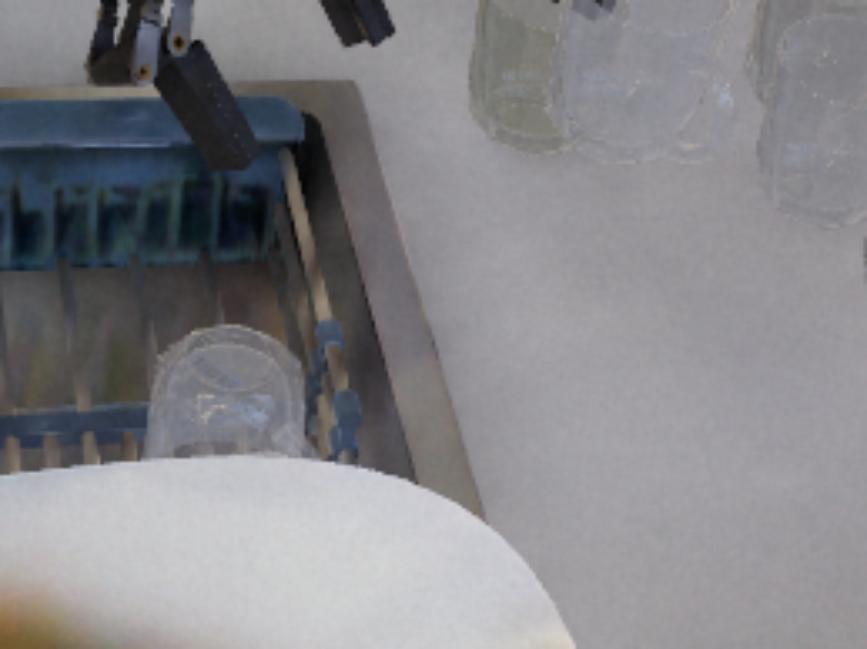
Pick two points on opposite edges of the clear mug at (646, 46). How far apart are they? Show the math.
Actual size ≈ 7.4 cm
Opposite edges: (553, 46), (722, 46)
Size in the image = 722 - 553 = 169 px
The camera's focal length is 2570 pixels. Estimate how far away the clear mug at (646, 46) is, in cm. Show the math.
Depth = focal length * actual size / size in the image = 2570 * 7.4 / 169 = 112.5 cm
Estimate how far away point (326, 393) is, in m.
1.18
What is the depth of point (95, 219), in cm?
128.4
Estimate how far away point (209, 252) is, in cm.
131.5
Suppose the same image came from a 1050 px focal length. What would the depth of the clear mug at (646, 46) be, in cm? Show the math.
Depth = focal length * actual size / size in the image = 1050 * 7.4 / 169 = 46.0 cm
